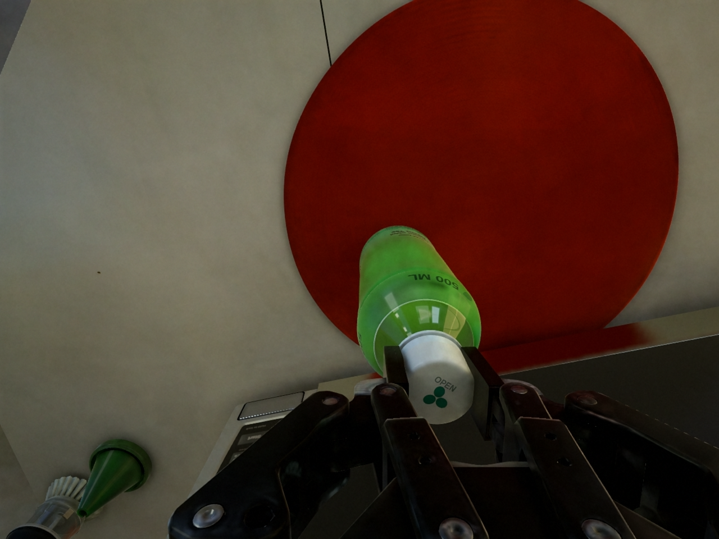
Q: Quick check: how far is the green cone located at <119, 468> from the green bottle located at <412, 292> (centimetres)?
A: Approx. 43.9 cm.
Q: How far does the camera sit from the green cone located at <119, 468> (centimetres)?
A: Approx. 42.5 cm.
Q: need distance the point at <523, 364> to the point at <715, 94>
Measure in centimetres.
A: Approx. 29.4 cm.
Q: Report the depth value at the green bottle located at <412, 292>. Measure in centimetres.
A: Approx. 18.1 cm.
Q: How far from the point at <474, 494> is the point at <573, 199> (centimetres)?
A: Approx. 34.9 cm.
